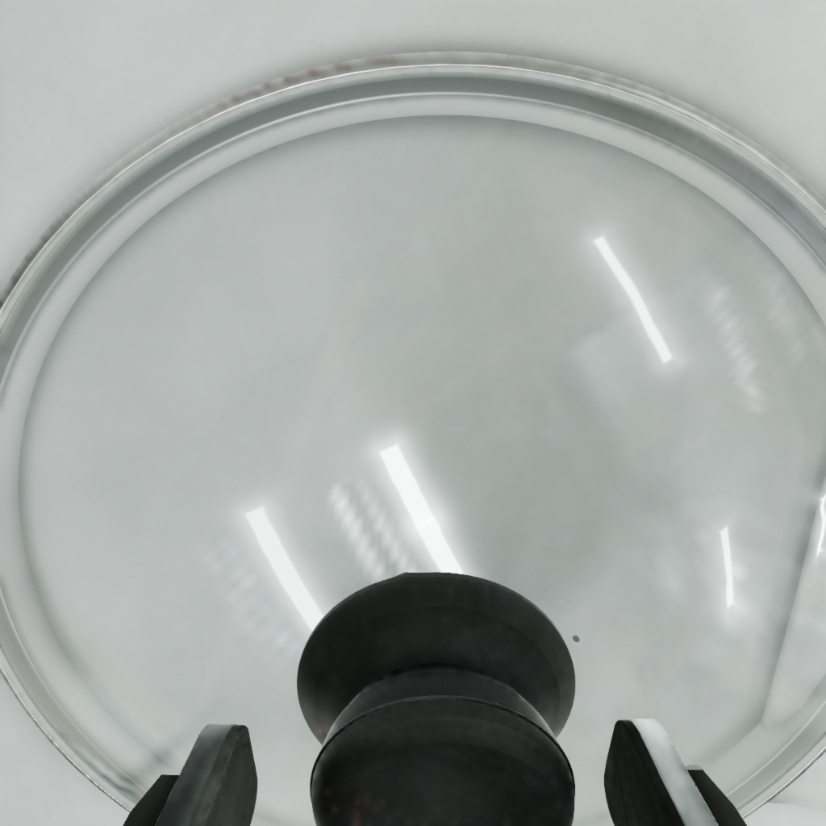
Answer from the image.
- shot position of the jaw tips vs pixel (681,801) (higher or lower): higher
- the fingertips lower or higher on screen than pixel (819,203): lower
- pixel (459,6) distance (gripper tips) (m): 0.142
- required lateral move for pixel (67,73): left
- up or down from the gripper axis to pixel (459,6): up
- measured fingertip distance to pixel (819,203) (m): 0.125
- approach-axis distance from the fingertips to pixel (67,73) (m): 0.038
